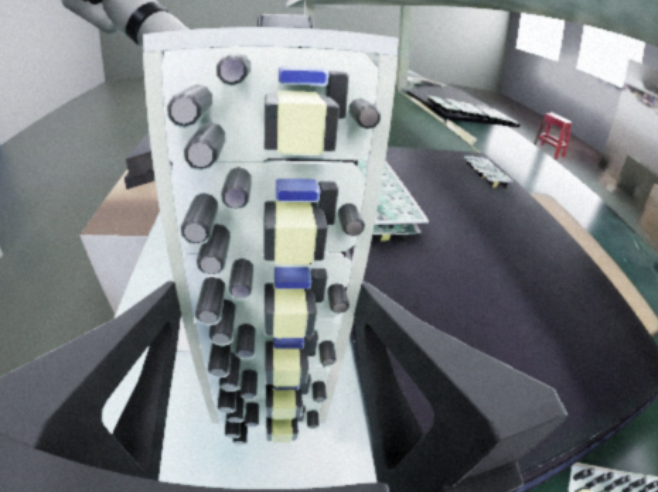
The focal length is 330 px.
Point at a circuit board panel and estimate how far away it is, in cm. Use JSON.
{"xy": [272, 241], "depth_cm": 8.3}
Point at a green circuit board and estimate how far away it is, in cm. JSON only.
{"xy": [409, 212], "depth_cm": 34.9}
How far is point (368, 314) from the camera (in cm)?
9.9
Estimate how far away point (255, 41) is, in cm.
7.2
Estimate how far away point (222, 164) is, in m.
0.09
